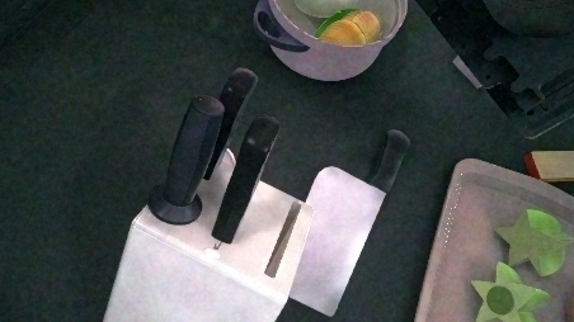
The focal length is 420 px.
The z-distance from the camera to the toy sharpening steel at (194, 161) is 157 millimeters.
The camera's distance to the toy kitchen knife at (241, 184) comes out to 158 millimeters.
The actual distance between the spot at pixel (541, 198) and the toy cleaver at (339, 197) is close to 167 millimeters.
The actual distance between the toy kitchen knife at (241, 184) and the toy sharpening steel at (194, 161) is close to 20 millimeters.
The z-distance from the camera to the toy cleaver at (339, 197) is 331 millimeters.
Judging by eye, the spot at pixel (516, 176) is 361 millimeters from the camera.
